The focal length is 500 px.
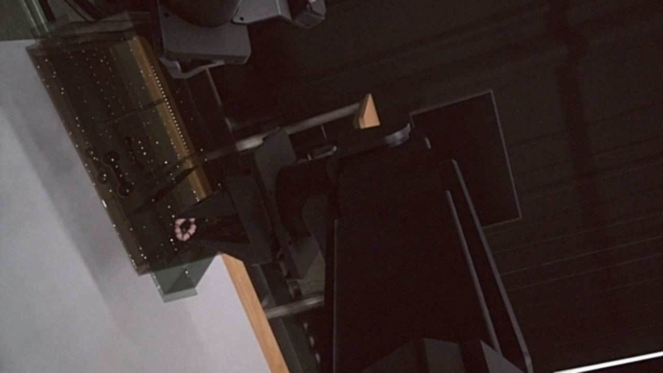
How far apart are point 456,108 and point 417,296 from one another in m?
1.773

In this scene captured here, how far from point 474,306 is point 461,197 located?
7.7 centimetres

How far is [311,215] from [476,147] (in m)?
1.697

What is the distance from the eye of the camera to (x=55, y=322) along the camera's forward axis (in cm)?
38.8

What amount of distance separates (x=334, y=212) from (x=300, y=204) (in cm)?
7.0

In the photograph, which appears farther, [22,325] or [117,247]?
[117,247]

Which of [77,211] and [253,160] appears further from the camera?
[77,211]

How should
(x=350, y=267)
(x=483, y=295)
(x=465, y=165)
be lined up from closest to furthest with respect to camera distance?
(x=483, y=295) → (x=350, y=267) → (x=465, y=165)

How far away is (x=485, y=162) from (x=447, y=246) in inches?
71.20

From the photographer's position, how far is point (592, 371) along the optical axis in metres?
1.620

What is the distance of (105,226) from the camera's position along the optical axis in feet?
1.560

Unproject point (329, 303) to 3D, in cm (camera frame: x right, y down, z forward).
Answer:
(-0.1, 5.3, 22.3)

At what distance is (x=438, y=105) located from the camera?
1.889m

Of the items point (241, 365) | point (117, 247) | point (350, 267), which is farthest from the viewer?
point (241, 365)

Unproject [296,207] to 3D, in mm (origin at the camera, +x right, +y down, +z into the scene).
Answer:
(-25, 15, 345)

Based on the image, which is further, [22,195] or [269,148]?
[22,195]

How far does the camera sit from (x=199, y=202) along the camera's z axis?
0.404m

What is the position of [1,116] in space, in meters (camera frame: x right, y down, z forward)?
(-0.260, -0.055, 0.391)

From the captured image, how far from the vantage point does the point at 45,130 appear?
43.3 cm

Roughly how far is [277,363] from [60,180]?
1.737 ft

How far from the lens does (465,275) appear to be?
0.201 m

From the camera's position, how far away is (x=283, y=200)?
348 mm

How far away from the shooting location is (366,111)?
167.9 cm
